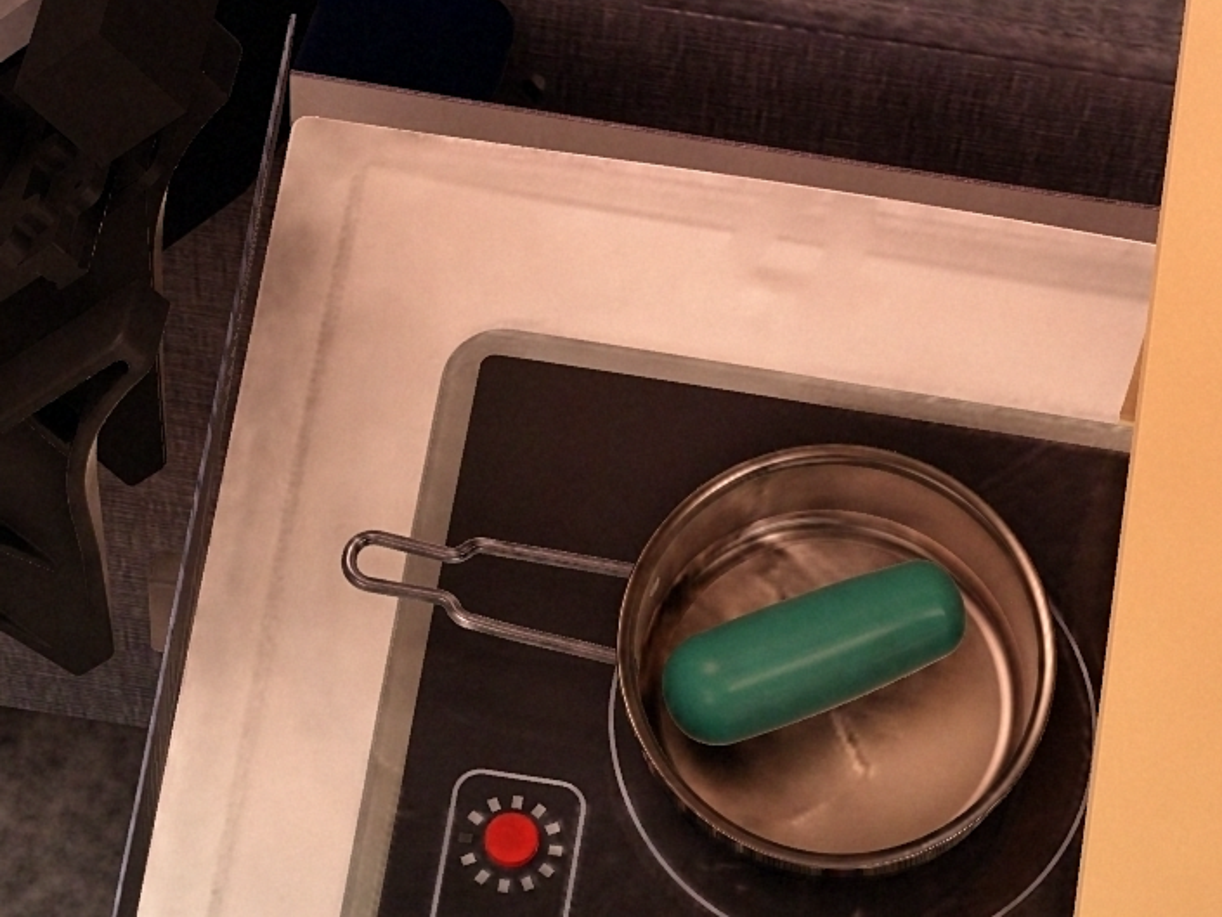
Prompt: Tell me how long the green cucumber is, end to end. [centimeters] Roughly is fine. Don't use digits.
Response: Seven centimetres.

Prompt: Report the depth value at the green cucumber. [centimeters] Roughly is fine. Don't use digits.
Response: One hundred twenty-one centimetres.

